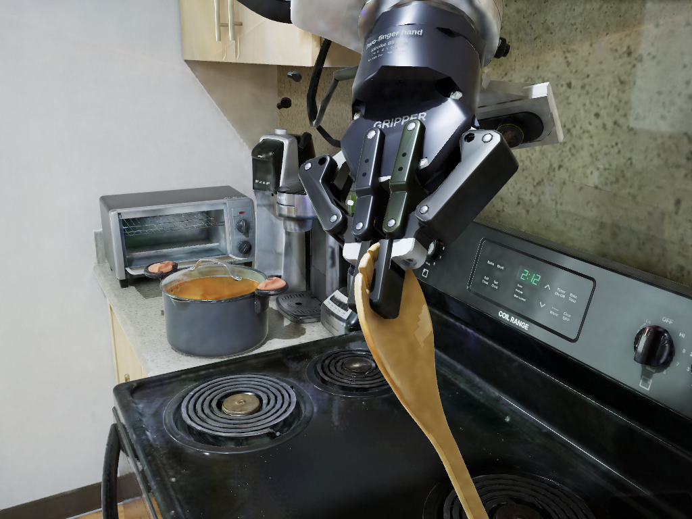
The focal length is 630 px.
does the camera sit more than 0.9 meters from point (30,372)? Yes
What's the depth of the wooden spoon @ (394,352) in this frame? Approx. 0.33 meters
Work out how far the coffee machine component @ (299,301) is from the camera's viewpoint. Approx. 1.56 meters
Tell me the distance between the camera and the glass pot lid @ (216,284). Approx. 1.30 meters
